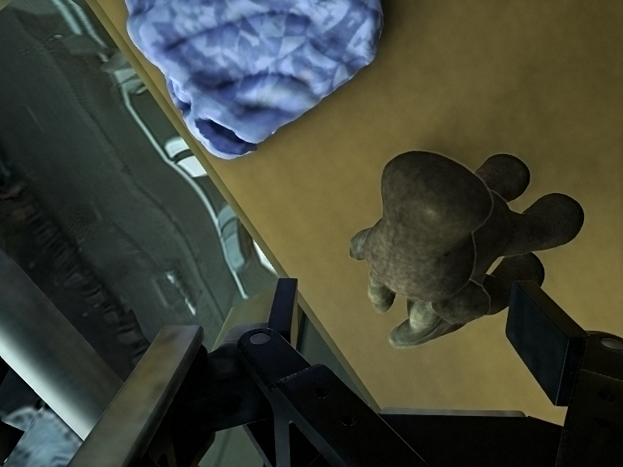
range offset the spot at pixel (453, 57) behind the spot at pixel (296, 376): 25.3 centimetres
front-most of the brown plush animal at (443, 256), the spot at pixel (565, 25): the brown plush animal at (443, 256)
depth offset the spot at pixel (424, 352) relative to the spot at pixel (32, 311): 18.9 centimetres
farther one between the spot at pixel (2, 311) and the spot at pixel (124, 451): the spot at pixel (2, 311)
the spot at pixel (424, 352)–the brown plush animal at (443, 256) distance: 26.8 centimetres
line length the spot at pixel (565, 25) to the spot at pixel (2, 311): 41.8 centimetres
